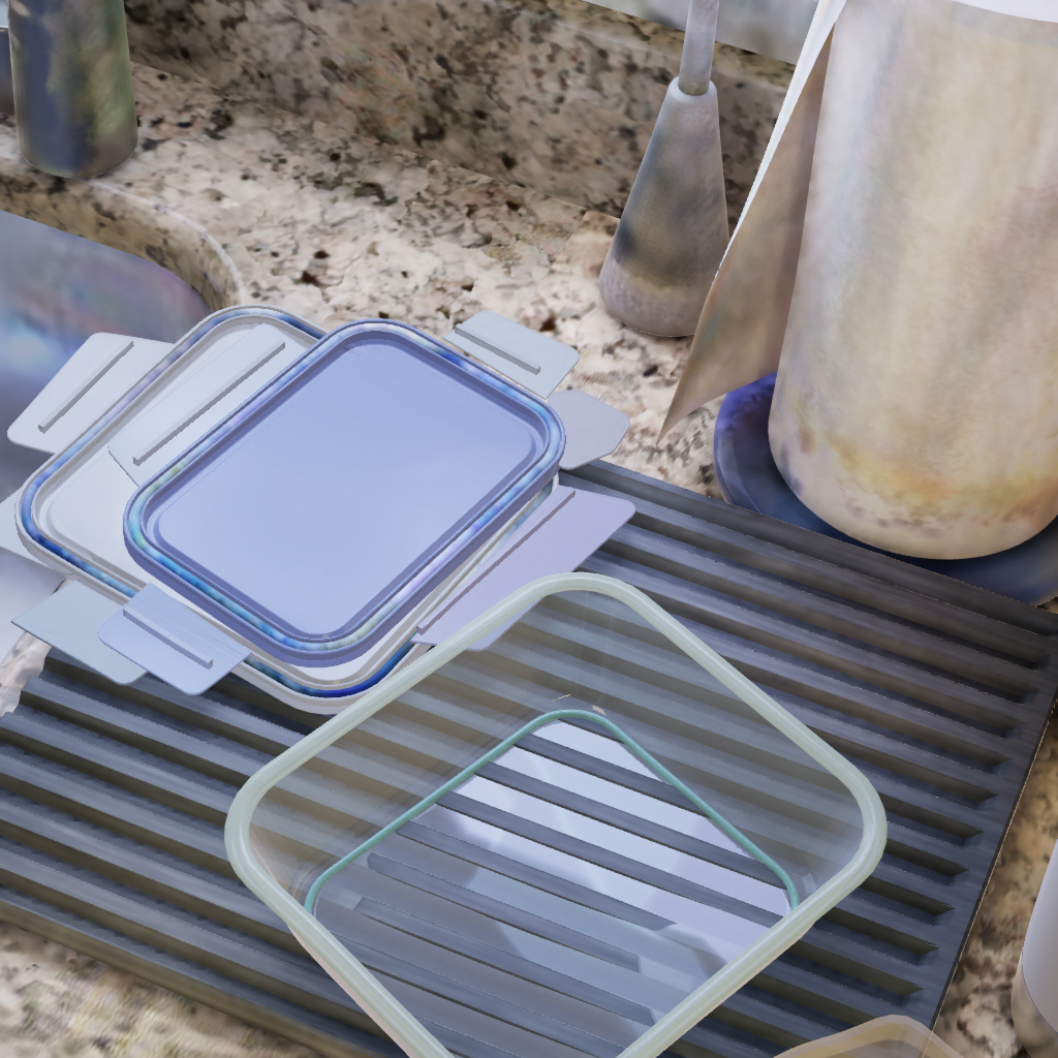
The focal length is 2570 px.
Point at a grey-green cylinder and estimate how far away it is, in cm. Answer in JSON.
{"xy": [75, 59], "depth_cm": 123.0}
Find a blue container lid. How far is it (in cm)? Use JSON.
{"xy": [236, 484], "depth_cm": 110.6}
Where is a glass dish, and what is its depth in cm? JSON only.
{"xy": [458, 701], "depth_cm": 101.3}
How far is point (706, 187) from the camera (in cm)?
118.3
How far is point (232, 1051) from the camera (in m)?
0.960
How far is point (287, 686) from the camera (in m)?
1.041
